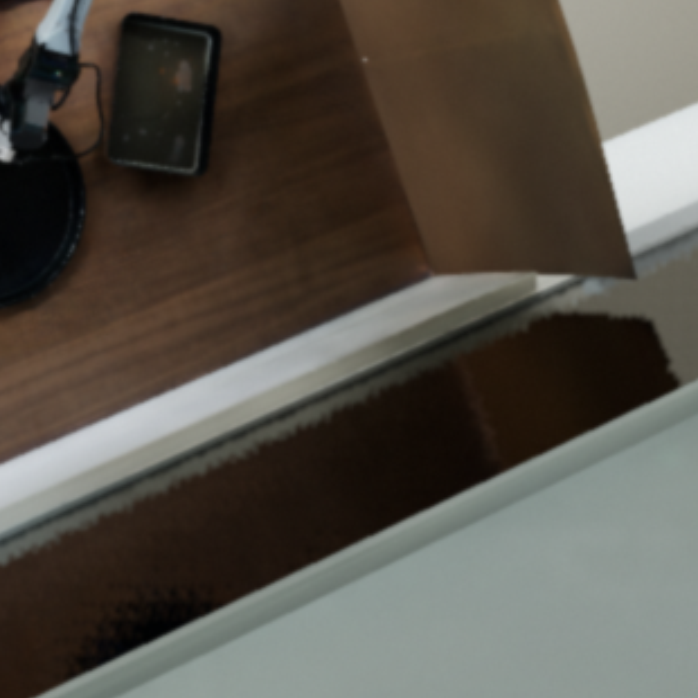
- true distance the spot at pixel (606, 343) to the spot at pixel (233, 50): 3 feet
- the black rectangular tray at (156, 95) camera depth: 13 feet
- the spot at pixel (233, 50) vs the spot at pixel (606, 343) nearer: the spot at pixel (606, 343)
